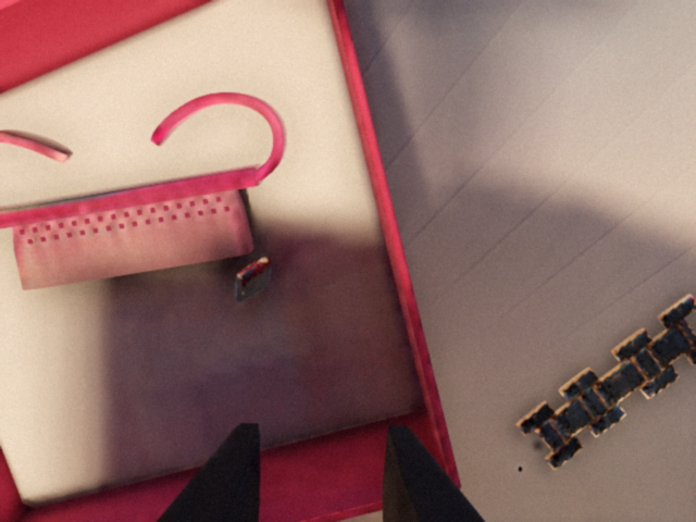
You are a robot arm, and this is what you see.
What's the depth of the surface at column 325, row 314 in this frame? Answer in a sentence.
The photo places the surface at column 325, row 314 at a depth of 6.4 inches.
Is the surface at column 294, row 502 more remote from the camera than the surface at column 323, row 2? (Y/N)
N.
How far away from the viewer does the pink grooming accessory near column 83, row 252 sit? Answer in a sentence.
The pink grooming accessory near column 83, row 252 has a depth from the camera of 5.9 inches.
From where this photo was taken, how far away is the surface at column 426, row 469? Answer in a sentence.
The surface at column 426, row 469 is at a depth of 3.6 inches.
